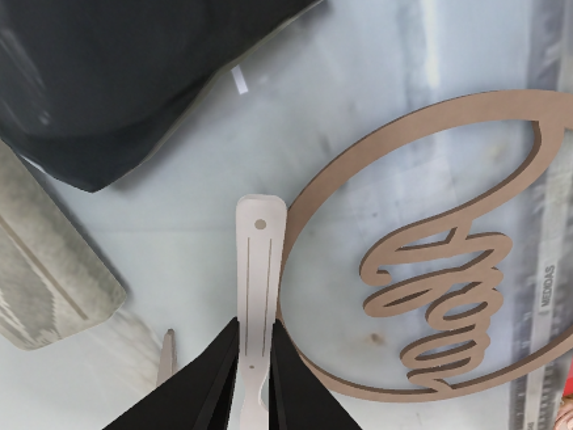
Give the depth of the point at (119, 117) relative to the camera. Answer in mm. 73 mm
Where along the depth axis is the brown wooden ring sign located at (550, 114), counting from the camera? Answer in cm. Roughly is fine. 10 cm
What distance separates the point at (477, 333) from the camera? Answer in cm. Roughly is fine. 14 cm
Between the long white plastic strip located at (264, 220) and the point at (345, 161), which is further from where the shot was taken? The point at (345, 161)
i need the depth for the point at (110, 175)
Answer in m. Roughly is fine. 0.09 m
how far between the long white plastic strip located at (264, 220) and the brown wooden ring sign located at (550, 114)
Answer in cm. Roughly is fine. 11 cm
